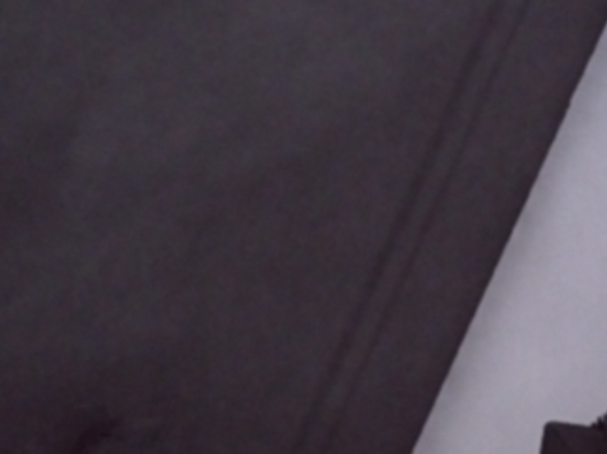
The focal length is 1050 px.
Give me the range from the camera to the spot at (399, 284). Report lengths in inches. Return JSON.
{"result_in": 6.2}
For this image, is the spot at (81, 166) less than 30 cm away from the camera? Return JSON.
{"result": true}
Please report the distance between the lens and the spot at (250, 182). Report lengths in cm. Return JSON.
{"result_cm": 15.0}
